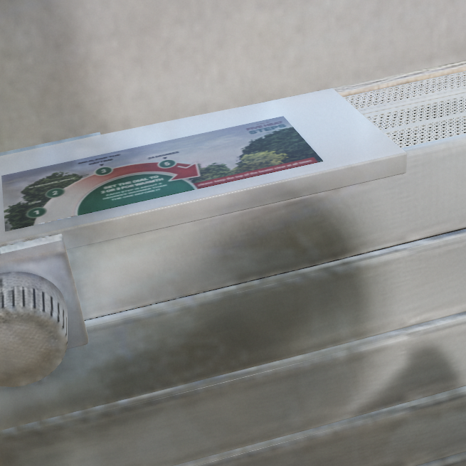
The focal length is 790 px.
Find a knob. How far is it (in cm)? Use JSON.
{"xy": [10, 317], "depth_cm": 43.9}
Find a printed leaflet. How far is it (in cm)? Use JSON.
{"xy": [234, 163], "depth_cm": 51.7}
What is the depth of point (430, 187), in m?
0.520
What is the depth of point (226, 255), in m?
0.508
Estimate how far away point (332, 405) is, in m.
0.594
